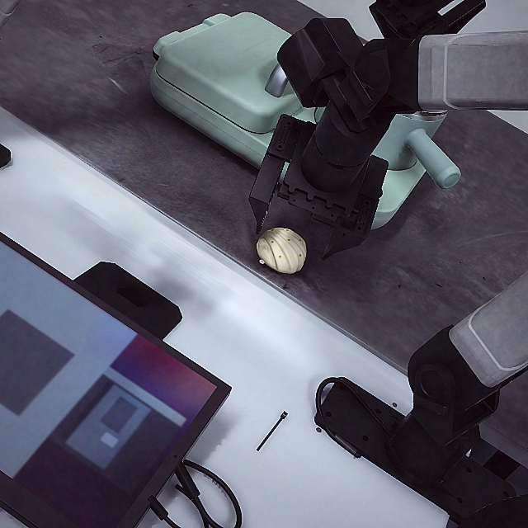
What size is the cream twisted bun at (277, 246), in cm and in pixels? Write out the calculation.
Real span ~ 5.6 cm
Edge pixels: (259, 238), (305, 260)
Span in pixels = sqrt((305 - 259)**2 + (260 - 238)**2) = 51 px
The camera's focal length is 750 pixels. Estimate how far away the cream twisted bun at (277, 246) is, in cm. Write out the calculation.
Distance = focal length * real span / span in pixels = 750 * 5.6 / 51 = 82.4 cm
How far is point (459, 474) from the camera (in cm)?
70.3
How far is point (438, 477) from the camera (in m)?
0.68
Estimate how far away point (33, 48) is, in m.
0.98
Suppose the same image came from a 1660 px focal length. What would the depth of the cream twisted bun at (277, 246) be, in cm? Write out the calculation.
Distance = focal length * real span / span in pixels = 1660 * 5.6 / 51 = 182.3 cm
